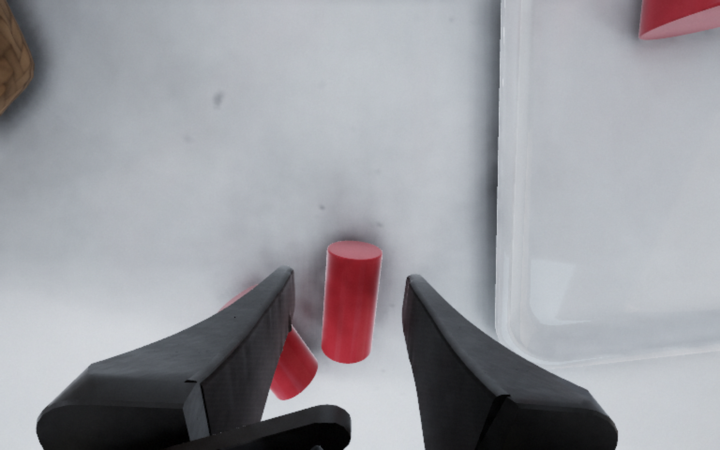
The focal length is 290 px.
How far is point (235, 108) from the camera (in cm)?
12.0
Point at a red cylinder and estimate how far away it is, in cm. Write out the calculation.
Position in the image: (342, 331)
Edges: (347, 363), (355, 241)
Span in the image = √((355 - 347)² + (363 - 241)²) = 122 px
Actual span ≈ 5.3 cm
Depth = focal length · actual span / span in the image = 290 · 5.3 / 122 = 12.6 cm
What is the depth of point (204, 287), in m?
0.140
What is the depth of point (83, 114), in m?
0.119
